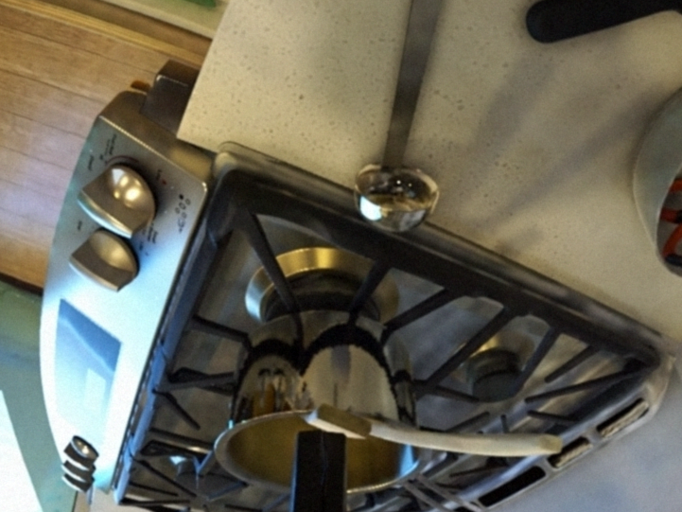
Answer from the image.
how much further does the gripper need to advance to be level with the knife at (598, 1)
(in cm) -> roughly 19.7cm
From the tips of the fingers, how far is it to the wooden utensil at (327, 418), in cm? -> roughly 6.4cm
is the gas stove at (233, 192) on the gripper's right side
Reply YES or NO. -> NO
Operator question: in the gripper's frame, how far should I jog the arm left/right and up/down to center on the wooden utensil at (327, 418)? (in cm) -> right 0.1cm, down 3.8cm
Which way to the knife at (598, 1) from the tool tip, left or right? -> right
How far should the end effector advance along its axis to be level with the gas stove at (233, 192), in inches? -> roughly 8.3in
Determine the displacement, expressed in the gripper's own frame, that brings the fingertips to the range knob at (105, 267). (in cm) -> left 18.2cm, down 5.9cm, forward 23.3cm
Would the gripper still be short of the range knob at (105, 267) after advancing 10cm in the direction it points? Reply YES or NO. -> YES
